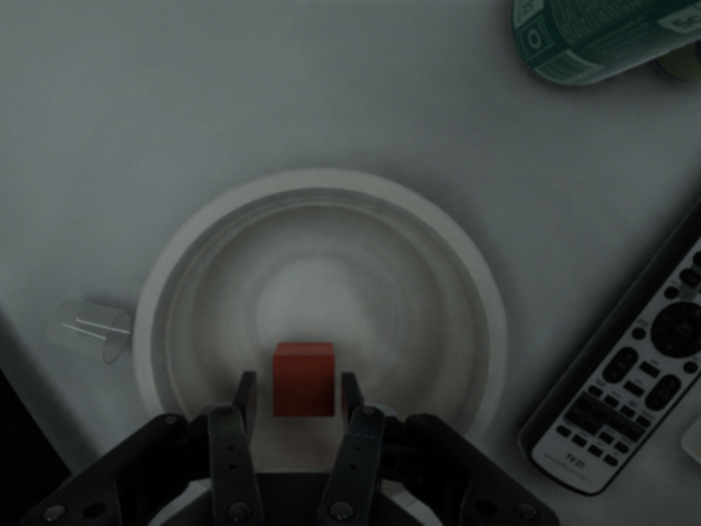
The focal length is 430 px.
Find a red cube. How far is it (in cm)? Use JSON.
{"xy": [296, 364], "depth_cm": 20.6}
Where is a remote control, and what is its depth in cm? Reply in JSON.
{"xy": [619, 406], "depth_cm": 22.3}
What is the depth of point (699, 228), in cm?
20.8
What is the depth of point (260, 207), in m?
0.178
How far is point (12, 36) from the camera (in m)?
0.216
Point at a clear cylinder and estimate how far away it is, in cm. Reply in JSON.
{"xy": [96, 324], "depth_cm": 21.4}
